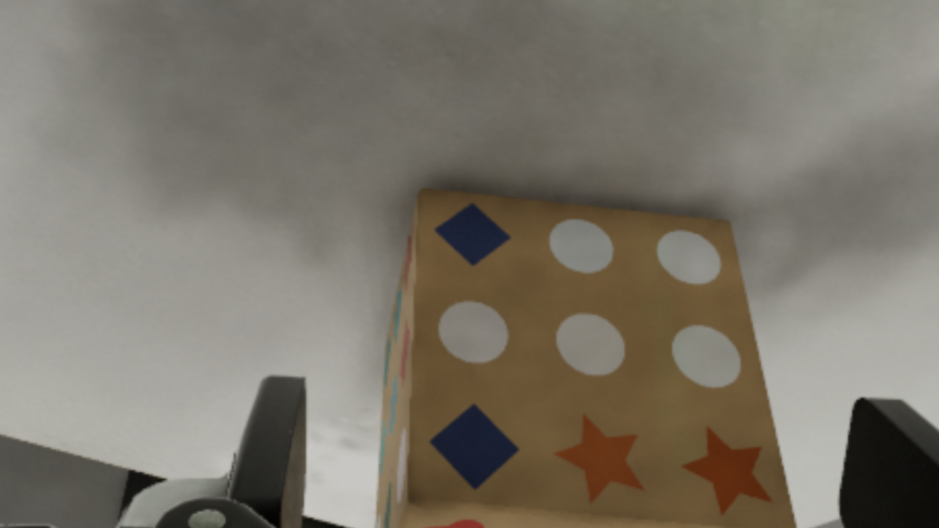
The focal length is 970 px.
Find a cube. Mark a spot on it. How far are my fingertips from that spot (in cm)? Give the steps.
Where the fingertips would meet: pixel (562, 405), depth ≈ 16.3 cm
Cube: pixel (528, 460), depth ≈ 14.3 cm
Forward = object depth − fingertip depth = 14.3 − 16.3 = -2.0 cm
Right of the fingertips ≈ -0.9 cm
Down from the fingertips ≈ 0.3 cm
Straight-line distance = √(forward² + right² + down²) = √((-2.0)² + (-0.9)² + 0.3²) = 2.2 cm
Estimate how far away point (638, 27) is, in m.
0.14
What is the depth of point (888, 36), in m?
0.14
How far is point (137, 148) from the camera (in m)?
0.17
